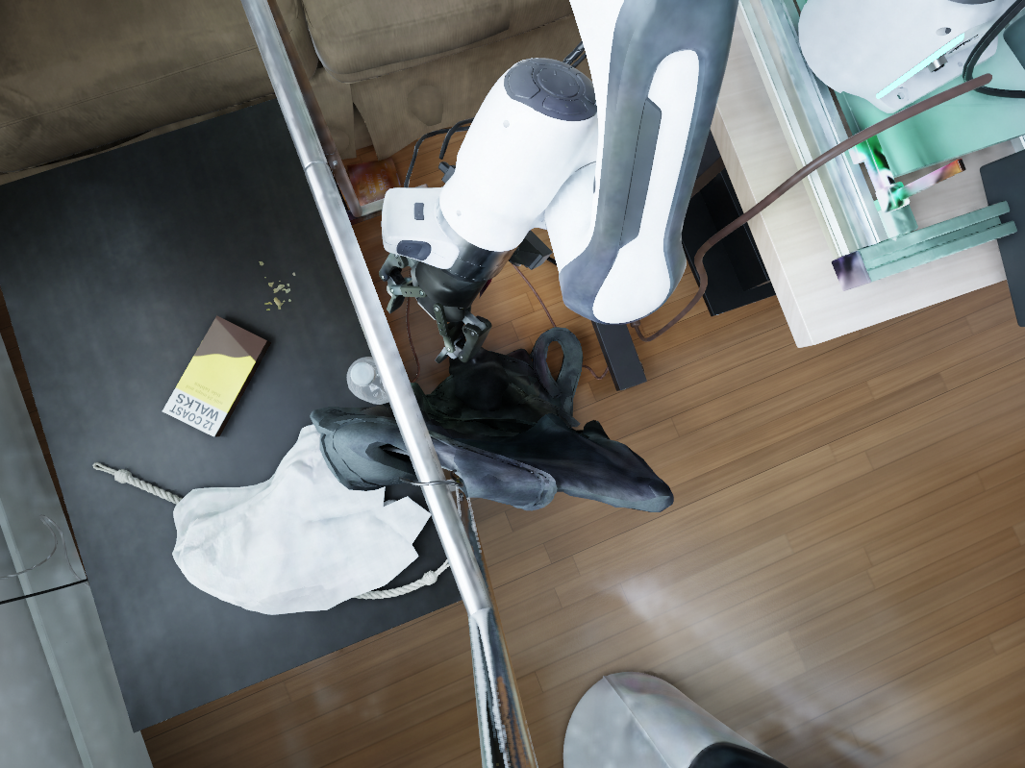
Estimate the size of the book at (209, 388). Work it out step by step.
True size ≈ 17.2 cm
Edge pixels: (190, 425), (243, 328)
Size in pixels = √((243 − 190)² + (425 − 328)²) = 111 px
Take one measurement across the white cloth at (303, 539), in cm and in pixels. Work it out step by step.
True size ≈ 22.1 cm
Edge pixels: (269, 478), (339, 603)
Size in pixels = √((339 − 269)² + (603 − 478)²) = 143 px
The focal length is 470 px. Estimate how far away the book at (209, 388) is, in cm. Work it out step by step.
Depth = focal length × true size ÷ size in pixels = 470 × 17.2 ÷ 111 = 72.8 cm
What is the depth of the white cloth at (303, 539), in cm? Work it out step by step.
Depth = focal length × true size ÷ size in pixels = 470 × 22.1 ÷ 143 = 72.6 cm
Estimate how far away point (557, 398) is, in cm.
121.8
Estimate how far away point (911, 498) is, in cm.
127.9
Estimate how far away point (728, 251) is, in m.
1.16
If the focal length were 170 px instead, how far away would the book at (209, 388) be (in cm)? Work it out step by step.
Depth = focal length × true size ÷ size in pixels = 170 × 17.2 ÷ 111 = 26.3 cm
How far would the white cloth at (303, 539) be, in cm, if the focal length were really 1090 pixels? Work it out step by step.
Depth = focal length × true size ÷ size in pixels = 1090 × 22.1 ÷ 143 = 168.5 cm
